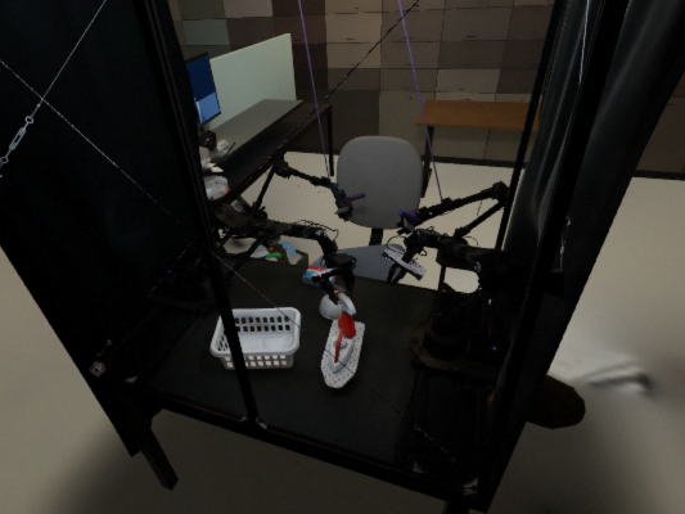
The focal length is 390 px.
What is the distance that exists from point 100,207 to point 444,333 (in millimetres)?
1153

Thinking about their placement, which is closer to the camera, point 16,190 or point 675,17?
point 675,17

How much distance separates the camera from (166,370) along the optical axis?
1265 millimetres

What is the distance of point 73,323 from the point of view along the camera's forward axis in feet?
3.81

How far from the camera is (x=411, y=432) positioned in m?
1.09

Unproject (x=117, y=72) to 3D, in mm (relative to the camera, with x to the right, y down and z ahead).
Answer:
(-710, -580, 1196)

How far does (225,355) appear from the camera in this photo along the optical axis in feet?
3.87

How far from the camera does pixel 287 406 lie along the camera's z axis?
1156 millimetres

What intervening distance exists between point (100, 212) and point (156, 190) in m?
0.27

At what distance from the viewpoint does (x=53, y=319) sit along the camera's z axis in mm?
1096

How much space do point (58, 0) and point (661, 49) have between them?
4.263ft

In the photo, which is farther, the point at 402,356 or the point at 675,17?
the point at 402,356

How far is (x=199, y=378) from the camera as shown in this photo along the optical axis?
1.24m

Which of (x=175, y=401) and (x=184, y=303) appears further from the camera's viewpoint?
(x=184, y=303)

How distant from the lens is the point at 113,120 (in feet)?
3.99

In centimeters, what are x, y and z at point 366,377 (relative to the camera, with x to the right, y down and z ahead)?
(7.3, 37.8, 124.1)

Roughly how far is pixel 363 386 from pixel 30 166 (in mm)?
1098

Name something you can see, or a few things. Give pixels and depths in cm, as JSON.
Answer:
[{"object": "white board", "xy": [334, 381], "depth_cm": 118.7}, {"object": "red handled toy iron", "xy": [337, 346], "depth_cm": 120.8}, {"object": "white plastic basket", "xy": [273, 352], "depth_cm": 118.1}]
